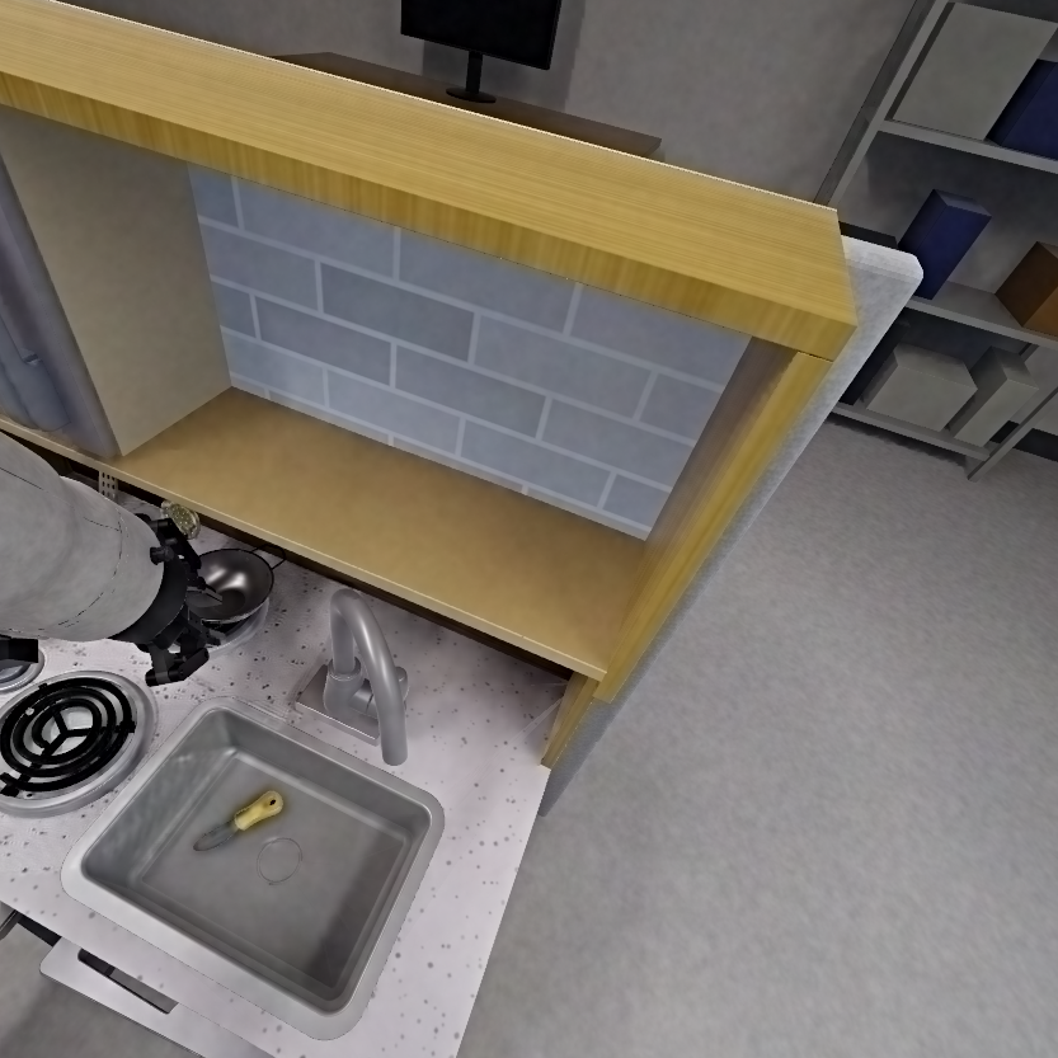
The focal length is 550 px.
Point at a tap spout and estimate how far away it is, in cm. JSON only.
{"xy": [346, 607], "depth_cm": 37.8}
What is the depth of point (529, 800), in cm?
51.5
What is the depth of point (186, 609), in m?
0.426
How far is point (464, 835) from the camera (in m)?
0.487
